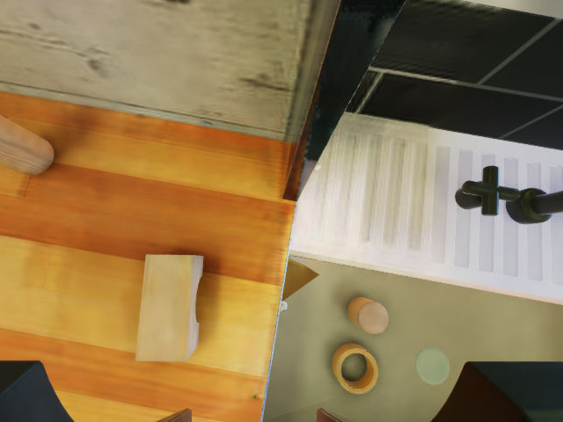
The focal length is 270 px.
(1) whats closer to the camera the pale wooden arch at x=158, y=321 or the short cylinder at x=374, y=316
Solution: The pale wooden arch
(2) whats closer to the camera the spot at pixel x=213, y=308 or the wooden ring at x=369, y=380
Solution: The spot at pixel x=213, y=308
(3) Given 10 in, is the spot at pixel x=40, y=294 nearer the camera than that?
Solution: Yes
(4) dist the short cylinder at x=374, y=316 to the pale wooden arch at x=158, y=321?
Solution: 7.4 in
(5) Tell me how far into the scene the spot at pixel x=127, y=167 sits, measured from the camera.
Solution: 7.7 in
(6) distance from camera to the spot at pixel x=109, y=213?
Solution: 7.4 in
